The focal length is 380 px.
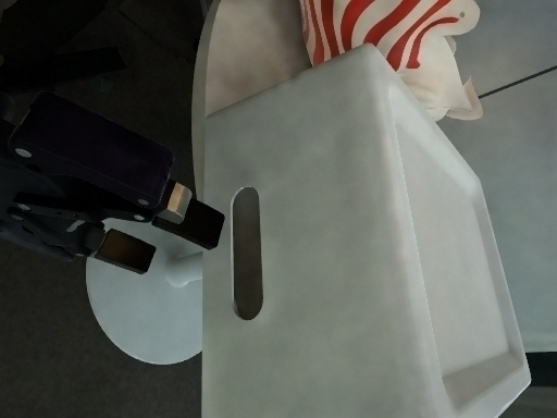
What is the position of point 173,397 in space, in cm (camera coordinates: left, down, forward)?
(29.6, 53.2, 106.0)

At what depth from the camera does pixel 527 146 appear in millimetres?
1363

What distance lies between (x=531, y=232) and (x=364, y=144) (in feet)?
4.75

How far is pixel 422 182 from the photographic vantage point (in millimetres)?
318

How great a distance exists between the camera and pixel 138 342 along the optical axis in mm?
1007

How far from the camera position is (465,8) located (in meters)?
0.45

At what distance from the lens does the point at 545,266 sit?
4.521 feet

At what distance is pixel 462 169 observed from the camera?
44.0 cm

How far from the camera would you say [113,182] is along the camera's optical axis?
6.08 inches

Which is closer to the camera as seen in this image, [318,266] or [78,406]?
[318,266]

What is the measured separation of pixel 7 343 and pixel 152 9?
118.0cm

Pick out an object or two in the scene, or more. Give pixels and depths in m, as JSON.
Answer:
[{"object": "white box", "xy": [368, 192], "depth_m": 0.233}]

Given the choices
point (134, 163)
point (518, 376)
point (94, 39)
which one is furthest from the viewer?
point (94, 39)

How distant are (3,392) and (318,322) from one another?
0.85 metres

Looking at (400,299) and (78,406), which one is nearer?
(400,299)

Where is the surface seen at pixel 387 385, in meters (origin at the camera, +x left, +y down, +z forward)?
(-0.058, 0.093, 0.199)

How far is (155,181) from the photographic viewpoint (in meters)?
0.16

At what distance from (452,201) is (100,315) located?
2.897 ft
